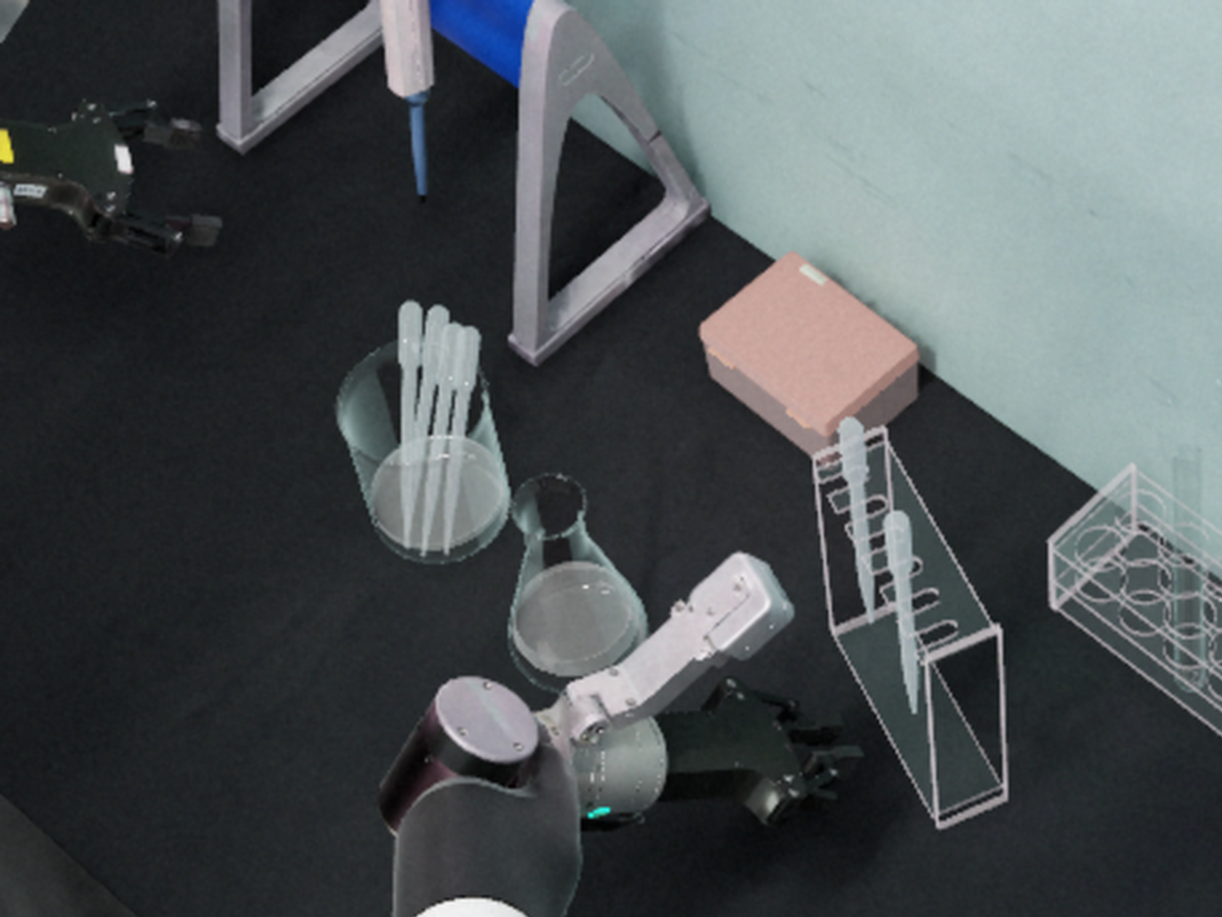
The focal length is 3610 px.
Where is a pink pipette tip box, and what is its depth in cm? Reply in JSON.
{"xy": [808, 324], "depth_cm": 228.0}
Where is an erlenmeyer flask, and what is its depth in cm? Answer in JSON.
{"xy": [589, 610], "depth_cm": 215.1}
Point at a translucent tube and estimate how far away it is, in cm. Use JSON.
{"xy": [431, 327], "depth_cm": 219.0}
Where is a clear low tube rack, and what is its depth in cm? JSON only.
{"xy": [1086, 578], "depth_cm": 221.6}
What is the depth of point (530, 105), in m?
2.192
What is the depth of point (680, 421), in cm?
231.2
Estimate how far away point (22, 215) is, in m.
2.441
